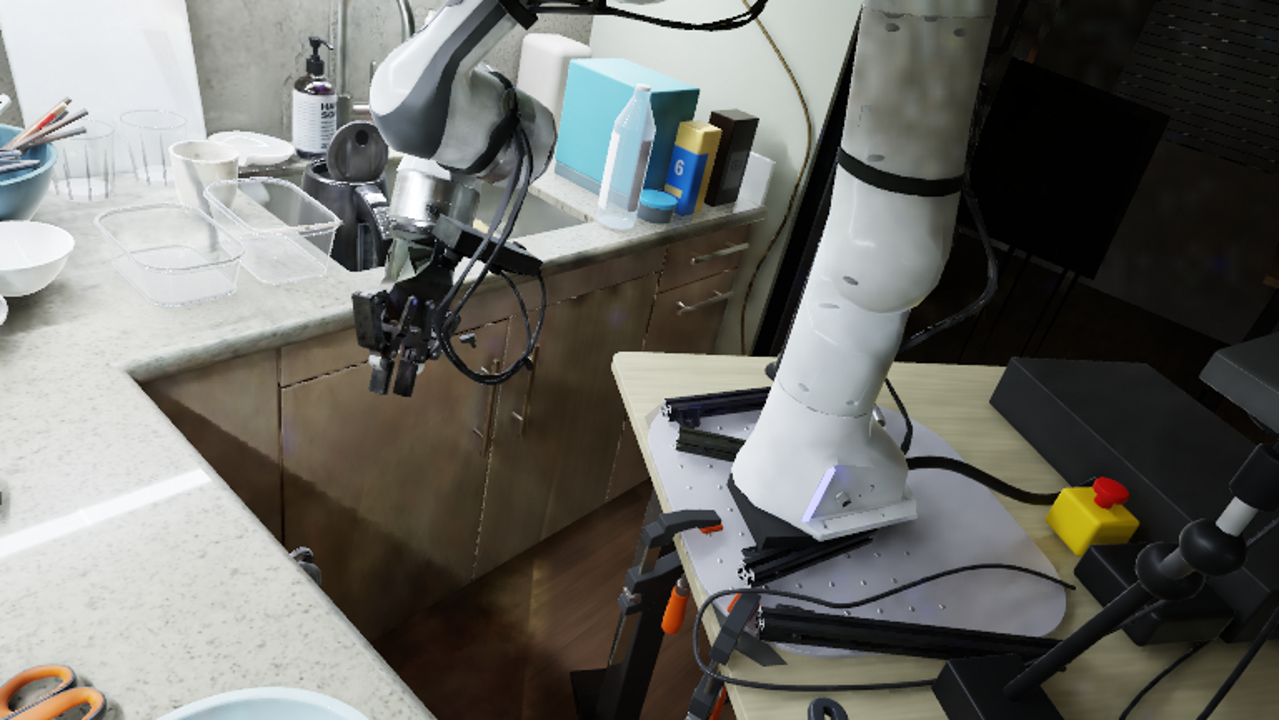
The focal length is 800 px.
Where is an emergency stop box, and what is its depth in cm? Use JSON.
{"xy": [1116, 525], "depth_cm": 99.2}
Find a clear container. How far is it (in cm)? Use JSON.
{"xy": [165, 240], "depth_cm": 109.7}
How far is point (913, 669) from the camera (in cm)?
81.2
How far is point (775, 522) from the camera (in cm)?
88.8
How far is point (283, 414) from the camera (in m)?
1.10
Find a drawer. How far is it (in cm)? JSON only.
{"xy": [685, 305], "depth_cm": 176.5}
